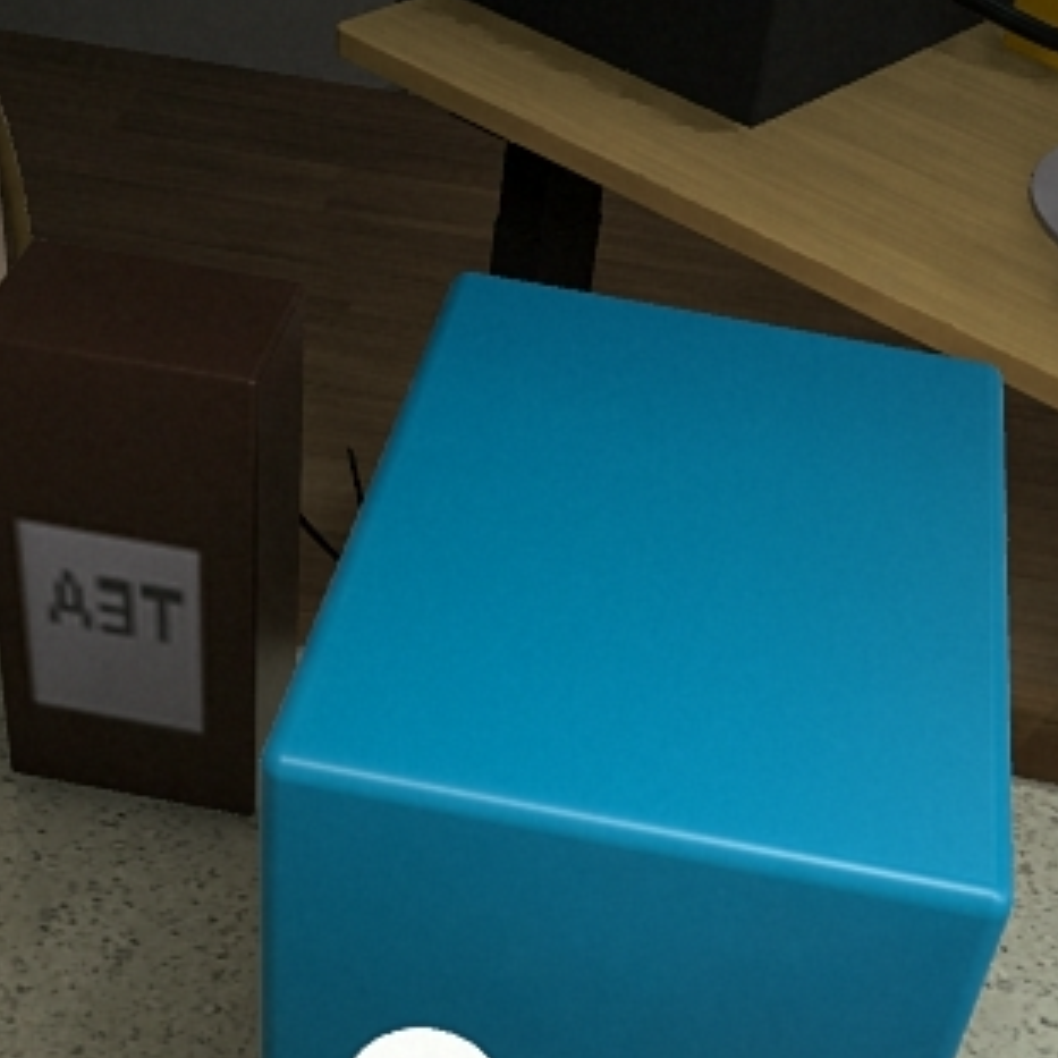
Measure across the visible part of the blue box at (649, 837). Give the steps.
Actual size: about 15.9 cm
Edge pixels: (282, 700), (989, 964)
Size in pixels = sqrt((989 - 282)^2 + (964 - 700)^2) = 755 px
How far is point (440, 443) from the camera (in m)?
0.503
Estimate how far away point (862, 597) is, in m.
0.472
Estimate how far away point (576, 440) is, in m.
0.510
